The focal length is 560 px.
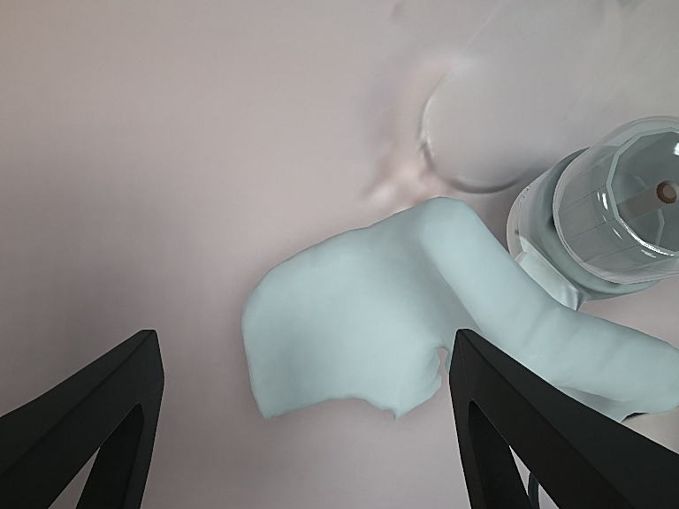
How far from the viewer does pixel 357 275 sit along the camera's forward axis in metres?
0.202

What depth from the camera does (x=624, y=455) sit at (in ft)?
0.215

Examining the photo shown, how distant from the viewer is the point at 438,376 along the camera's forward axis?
0.220 meters

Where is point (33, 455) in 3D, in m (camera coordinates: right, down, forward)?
(-0.036, 0.024, 0.066)

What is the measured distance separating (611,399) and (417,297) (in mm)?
68

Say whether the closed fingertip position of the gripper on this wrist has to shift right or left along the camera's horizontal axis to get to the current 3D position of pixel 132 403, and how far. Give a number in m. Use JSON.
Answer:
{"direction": "left", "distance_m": 0.029}

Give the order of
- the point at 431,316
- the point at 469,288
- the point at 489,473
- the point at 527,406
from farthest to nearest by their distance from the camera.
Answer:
the point at 431,316
the point at 469,288
the point at 489,473
the point at 527,406

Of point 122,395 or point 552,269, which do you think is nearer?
point 122,395

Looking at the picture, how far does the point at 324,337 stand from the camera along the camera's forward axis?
20.6cm

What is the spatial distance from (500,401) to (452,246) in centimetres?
8.2

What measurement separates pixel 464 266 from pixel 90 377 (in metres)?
0.111

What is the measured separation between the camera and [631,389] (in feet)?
0.561

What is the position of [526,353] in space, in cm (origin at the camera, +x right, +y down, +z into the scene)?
(5.2, 2.8, 15.7)

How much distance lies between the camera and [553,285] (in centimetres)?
20.3

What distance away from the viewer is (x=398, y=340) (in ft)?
0.667

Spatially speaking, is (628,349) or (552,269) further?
(552,269)

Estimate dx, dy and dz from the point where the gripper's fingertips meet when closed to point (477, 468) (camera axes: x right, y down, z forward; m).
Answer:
(0.031, 0.018, -0.016)

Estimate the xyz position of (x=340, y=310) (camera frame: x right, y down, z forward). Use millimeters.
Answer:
(0, 21, 206)

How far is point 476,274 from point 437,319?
0.115 ft

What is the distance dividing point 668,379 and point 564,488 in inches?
5.19

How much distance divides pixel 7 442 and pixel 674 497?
7.5cm

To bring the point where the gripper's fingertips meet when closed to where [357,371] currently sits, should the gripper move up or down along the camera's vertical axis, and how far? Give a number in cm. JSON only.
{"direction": "down", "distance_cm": 2.2}

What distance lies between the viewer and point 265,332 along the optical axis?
20.4 centimetres

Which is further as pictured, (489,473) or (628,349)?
(628,349)

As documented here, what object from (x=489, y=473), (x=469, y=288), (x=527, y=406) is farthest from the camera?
(x=469, y=288)

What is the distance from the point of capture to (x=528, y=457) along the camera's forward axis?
80 mm

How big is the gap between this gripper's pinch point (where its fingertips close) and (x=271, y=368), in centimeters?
8.8
